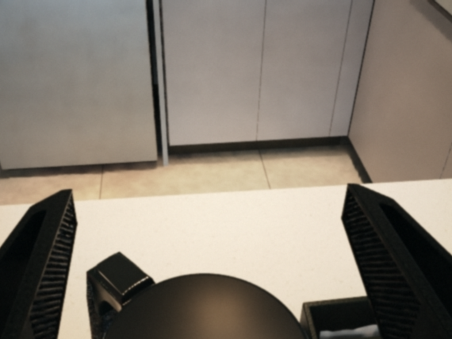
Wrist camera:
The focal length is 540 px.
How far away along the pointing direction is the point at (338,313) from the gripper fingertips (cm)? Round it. 20 cm
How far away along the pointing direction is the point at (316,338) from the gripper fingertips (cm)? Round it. 17 cm
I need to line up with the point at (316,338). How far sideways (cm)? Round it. 10 cm to the right
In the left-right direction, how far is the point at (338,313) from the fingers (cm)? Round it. 13 cm to the right
